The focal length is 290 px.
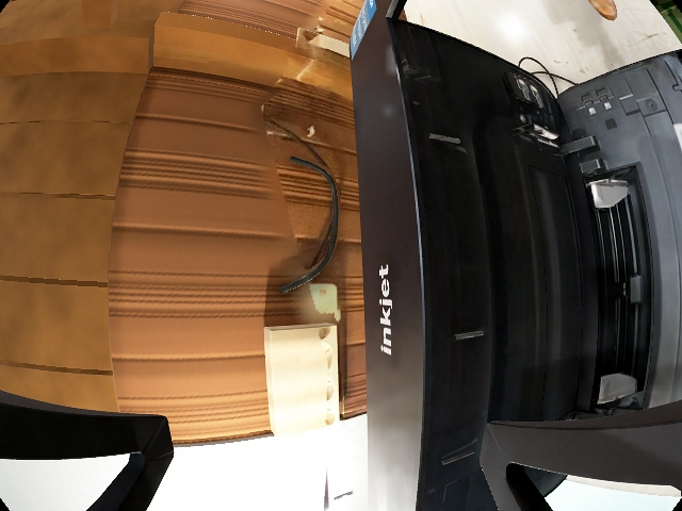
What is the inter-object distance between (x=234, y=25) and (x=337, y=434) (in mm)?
589

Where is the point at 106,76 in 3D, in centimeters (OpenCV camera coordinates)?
(-32.4, -24.7, 24.7)

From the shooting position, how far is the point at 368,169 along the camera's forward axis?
0.132 m

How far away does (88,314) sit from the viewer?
22.8cm

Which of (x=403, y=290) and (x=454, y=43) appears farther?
(x=454, y=43)

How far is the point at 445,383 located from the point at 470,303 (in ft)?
0.164

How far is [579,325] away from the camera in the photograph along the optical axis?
0.682 feet

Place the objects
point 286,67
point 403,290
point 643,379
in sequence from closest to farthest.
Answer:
point 403,290, point 643,379, point 286,67

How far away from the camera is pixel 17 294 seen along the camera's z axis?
6.90 inches

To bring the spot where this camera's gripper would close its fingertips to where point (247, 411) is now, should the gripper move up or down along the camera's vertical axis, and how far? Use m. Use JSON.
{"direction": "down", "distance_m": 0.144}

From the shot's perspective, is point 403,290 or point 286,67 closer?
point 403,290

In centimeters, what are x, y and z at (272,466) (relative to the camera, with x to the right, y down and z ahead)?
(-9.2, 28.4, 30.7)

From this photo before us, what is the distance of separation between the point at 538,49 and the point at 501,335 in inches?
18.61

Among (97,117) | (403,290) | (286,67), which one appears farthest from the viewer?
(286,67)

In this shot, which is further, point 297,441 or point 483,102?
point 297,441

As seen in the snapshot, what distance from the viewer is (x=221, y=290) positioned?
32.2cm

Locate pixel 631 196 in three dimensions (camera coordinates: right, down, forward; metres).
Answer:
(0.319, -0.065, 0.197)

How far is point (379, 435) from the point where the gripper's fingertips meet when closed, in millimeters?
65

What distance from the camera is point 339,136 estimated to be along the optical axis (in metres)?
0.444

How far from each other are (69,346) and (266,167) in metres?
0.341

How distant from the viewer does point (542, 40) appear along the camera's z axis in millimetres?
299

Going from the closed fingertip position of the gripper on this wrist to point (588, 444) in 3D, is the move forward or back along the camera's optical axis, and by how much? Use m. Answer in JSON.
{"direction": "back", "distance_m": 0.035}

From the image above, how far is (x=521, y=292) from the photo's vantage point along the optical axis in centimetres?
18.7

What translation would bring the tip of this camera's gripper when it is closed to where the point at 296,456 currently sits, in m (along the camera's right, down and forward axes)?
(-0.056, 0.223, 0.264)

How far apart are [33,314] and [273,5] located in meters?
0.641

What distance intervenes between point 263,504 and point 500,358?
37.0 cm

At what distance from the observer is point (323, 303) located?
1.284 ft
